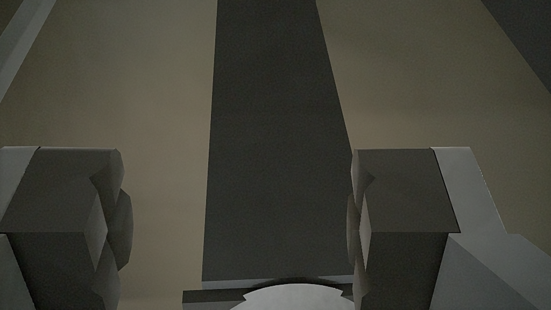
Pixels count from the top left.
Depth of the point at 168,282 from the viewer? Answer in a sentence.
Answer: The camera is separated from the point at 168,282 by 178 centimetres.
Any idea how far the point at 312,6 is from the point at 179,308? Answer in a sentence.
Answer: In the real scene, the point at 312,6 and the point at 179,308 are separated by 125 centimetres, point to point.
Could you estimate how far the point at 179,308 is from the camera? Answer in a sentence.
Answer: Seen from the camera, the point at 179,308 lies at a depth of 185 centimetres.
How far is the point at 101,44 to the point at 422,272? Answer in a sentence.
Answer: Going straight from the point at 101,44 to the point at 422,272 covers 131 centimetres.
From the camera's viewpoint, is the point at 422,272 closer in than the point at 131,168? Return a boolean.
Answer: True
